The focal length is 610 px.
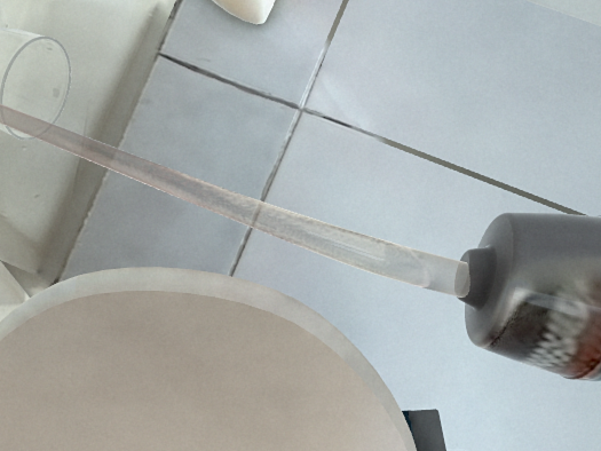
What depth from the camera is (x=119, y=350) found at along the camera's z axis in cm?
8.9

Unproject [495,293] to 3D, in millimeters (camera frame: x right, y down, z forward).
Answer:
(51, 18, 163)

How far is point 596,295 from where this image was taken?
6.05 inches

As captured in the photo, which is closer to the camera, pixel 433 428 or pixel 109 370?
pixel 109 370

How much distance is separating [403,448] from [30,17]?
20.58 inches

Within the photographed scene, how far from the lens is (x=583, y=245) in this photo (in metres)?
0.158

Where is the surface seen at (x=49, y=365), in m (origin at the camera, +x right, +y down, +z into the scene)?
(-0.038, 0.021, 0.089)

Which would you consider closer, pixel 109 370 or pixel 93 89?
pixel 109 370

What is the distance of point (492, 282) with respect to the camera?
166 mm

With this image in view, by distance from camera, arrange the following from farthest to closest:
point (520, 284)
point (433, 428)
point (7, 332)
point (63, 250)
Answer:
point (63, 250) > point (520, 284) > point (433, 428) > point (7, 332)

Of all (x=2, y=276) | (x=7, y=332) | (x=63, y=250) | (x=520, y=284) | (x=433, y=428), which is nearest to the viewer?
(x=7, y=332)

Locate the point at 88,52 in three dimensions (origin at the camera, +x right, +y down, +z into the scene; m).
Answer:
(-0.185, -0.152, 0.527)

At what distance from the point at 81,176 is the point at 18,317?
47.1 cm

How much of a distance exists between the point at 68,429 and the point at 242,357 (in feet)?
0.102

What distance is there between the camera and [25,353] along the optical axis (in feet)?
0.289

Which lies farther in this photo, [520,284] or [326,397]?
[520,284]

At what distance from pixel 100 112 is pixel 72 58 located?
0.051 m

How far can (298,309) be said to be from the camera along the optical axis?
0.299 feet

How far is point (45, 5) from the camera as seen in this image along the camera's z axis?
0.514m

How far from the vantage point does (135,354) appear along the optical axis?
0.089 meters

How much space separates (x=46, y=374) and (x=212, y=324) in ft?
0.089

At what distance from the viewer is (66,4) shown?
520mm
